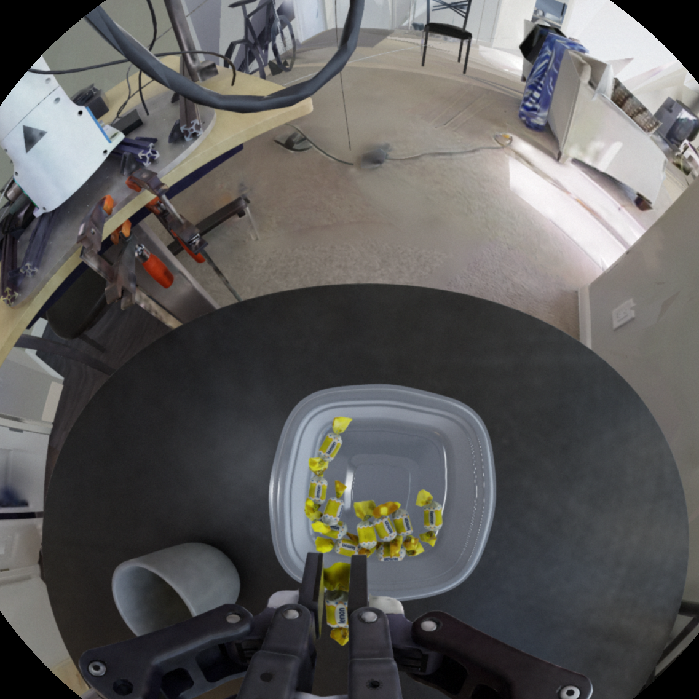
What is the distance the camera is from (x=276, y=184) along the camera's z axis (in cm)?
140.6

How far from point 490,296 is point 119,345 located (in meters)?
1.694

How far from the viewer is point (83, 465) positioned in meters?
0.267

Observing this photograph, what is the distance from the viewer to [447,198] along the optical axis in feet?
4.293

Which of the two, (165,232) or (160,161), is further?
(165,232)

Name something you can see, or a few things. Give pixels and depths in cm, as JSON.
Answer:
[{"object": "sweet", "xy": [379, 524], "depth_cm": 22.8}]

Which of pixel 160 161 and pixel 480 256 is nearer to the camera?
pixel 160 161

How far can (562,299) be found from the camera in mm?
1104

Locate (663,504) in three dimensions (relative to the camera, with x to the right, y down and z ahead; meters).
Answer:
(0.423, 0.205, 0.205)

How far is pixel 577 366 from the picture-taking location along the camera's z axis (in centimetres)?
27.6

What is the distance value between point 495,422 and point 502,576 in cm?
16.3

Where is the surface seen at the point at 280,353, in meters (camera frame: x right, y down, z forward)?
(-0.069, 0.004, 0.299)

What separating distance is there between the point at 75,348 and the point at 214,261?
2.433 feet

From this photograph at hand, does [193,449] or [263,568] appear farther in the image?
[193,449]

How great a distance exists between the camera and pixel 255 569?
23.0 cm

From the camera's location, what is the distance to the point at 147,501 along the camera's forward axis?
25.3 centimetres

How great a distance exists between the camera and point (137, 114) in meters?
0.349

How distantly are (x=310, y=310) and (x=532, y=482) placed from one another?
11.46 inches
